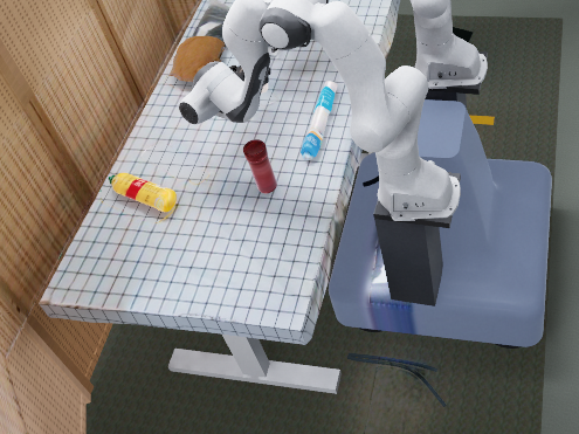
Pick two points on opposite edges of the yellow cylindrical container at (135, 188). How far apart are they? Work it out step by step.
Physical size ≈ 20.0 cm
Edge pixels: (112, 180), (175, 203)
Size in pixels = √((175 − 112)² + (203 − 180)²) = 67 px
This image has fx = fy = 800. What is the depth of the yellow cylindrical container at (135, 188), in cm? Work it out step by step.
Depth = focal length × physical size / size in pixels = 800 × 20.0 / 67 = 238.8 cm
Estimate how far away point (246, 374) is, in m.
2.647
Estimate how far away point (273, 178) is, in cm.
223.6
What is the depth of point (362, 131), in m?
1.850
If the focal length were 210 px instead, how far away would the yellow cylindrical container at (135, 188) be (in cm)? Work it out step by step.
Depth = focal length × physical size / size in pixels = 210 × 20.0 / 67 = 62.7 cm
